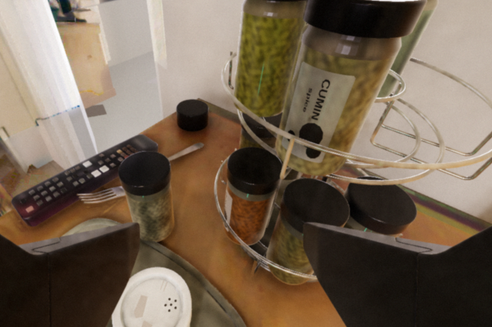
(1) For the TCP to reach the dark lid near column 195, row 110, what translation is needed in the TCP frame, in mm? Spell it out.
Solution: Twenty-six millimetres left, then eighty-four millimetres up, then three hundred twelve millimetres forward.
(2) Advance the TCP 81 millimetres along its approach direction: would it remain short of the black remote control near column 43, row 195? Write 1 for yes and 0 for no.
Solution: 1
(3) What forward advance puts the fingertips level with pixel column 246, row 7, in mm? Spell it out.
Solution: Fifty-nine millimetres.
(4) What up/down adjustment of the end effector, in its own frame, centers it on pixel column 246, row 7, in mm? Spell it out.
Solution: One hundred eighteen millimetres up.
(5) Teleop check: in the wrist view, should I jog up or down to line up with pixel column 280, row 47, and how far, in mm? Spell it out.
Solution: Ninety-five millimetres up.
(6) fingers to pixel column 85, row 171 how far
Use mm. Spell it out.
Solution: Two hundred sixty-one millimetres.
